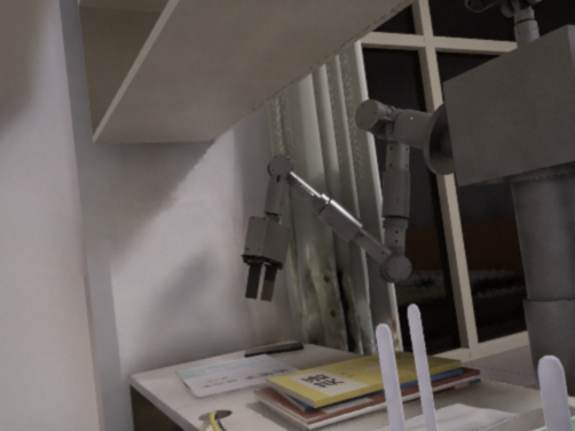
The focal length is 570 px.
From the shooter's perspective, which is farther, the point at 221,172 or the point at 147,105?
the point at 221,172

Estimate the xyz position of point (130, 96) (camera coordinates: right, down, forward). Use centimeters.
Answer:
(-28.3, -21.4, 102.9)

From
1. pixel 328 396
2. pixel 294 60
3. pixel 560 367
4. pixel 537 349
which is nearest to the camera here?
pixel 560 367

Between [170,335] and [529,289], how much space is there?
83.7 cm

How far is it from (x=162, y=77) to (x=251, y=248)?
422mm

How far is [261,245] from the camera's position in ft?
3.954

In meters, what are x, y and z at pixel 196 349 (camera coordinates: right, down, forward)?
(-0.228, 0.335, 1.431)

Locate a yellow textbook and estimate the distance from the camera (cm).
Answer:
(317,378), 90.4 cm

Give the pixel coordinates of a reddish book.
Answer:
(274, 400)

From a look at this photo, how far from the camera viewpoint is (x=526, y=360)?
2218mm

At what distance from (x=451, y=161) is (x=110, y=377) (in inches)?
36.48

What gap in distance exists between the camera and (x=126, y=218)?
1.390 metres

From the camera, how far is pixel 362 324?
150.0 centimetres

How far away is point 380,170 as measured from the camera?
2297 millimetres

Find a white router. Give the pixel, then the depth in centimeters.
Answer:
[386, 338], 42.5 centimeters

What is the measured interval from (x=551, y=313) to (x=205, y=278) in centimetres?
82.4

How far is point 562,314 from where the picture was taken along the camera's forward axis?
96.3cm

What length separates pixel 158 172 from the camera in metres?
1.437

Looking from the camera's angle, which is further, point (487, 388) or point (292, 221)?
point (292, 221)

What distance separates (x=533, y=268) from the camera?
1011 mm
